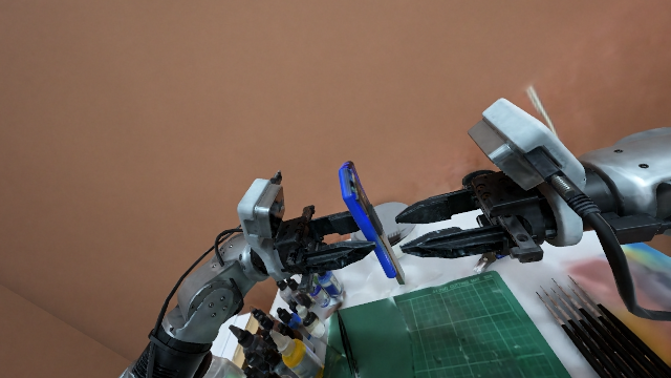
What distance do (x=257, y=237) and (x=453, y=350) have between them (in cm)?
29.6

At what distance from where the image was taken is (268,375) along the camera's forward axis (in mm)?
284

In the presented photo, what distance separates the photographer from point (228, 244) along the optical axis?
0.269 m

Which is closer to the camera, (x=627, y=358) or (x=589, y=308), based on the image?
(x=627, y=358)

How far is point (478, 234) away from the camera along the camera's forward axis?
162mm

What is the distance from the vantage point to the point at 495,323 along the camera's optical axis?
0.281 m

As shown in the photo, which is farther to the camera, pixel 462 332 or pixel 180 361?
pixel 462 332

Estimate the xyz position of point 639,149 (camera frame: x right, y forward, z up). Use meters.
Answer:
(0.195, 0.136, 0.025)

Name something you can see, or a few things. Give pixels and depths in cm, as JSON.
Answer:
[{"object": "tall blue paint bottle", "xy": [330, 282], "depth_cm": 43.6}, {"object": "tall yellow paint bottle", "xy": [305, 362], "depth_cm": 31.6}, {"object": "blue utility knife", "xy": [374, 229], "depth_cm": 19.6}, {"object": "black paint brush", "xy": [590, 356], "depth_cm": 21.7}]

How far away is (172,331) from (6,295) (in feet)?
4.231

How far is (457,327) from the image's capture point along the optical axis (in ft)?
0.982

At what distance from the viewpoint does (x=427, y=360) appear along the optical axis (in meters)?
0.285

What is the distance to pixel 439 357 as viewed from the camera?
282mm

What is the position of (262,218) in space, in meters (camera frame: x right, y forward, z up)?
(-0.065, 0.189, -0.027)

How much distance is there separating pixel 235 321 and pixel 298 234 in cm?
75.1

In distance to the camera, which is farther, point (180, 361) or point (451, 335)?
point (451, 335)

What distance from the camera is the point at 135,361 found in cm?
22.1

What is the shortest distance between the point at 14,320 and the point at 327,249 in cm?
145.4
